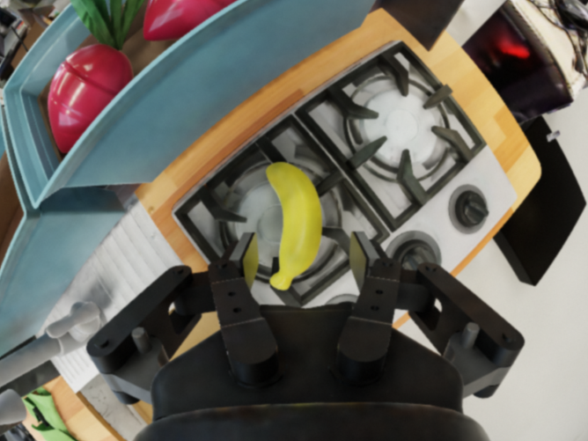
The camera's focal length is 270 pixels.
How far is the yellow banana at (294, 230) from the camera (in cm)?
19.4
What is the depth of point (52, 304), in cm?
18.9
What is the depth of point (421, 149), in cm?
22.4
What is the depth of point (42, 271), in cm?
13.5
